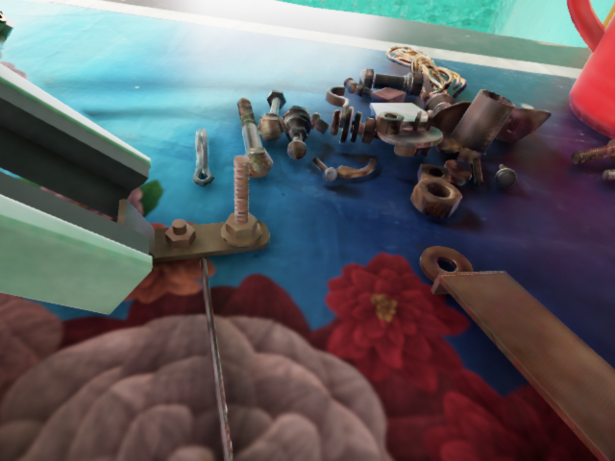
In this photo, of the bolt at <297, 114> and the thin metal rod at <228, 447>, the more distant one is the bolt.
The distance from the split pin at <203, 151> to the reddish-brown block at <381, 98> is 4.6 inches.
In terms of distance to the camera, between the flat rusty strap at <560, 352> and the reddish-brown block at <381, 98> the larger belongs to the reddish-brown block.
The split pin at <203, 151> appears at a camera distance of 7.0 inches.
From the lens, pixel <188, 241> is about 5.1 inches away.
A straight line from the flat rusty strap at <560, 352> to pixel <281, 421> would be 2.9 inches long.
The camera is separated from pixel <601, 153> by 8.3 inches.
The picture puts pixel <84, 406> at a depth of 3.6 inches.
